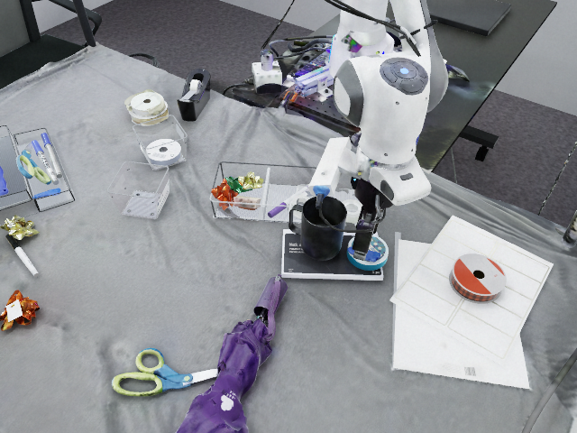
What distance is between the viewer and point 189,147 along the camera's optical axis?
4.127ft

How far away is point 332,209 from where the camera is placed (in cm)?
98.7

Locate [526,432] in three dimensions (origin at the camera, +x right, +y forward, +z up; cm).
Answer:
(36.3, 78.7, -32.9)

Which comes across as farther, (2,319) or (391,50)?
(391,50)

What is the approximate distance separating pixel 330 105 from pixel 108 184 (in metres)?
0.598

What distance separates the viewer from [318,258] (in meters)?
0.979

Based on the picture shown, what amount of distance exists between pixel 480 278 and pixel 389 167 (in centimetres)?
35.8

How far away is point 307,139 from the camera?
4.201 ft

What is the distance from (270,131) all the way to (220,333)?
59.2cm

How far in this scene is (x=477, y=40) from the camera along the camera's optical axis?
167.8cm

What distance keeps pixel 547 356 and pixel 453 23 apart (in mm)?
1229

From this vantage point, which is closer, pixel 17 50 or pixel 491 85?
pixel 491 85

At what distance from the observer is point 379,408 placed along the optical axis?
0.813 metres

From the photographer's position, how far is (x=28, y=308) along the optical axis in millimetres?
899

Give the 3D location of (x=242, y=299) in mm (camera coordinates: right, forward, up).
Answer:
(-86, 956, -153)

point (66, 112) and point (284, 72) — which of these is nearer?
point (66, 112)

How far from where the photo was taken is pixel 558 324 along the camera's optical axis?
92.9 centimetres

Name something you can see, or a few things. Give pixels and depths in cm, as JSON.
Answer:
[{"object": "clear container", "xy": [148, 132], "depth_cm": 121.5}, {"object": "white label sheets", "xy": [491, 332], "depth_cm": 90.9}, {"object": "plaid ribbon spool", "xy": [486, 277], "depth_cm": 96.1}, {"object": "purple umbrella", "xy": [247, 359], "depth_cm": 80.6}, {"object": "gold bow", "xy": [22, 225], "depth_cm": 103.8}]
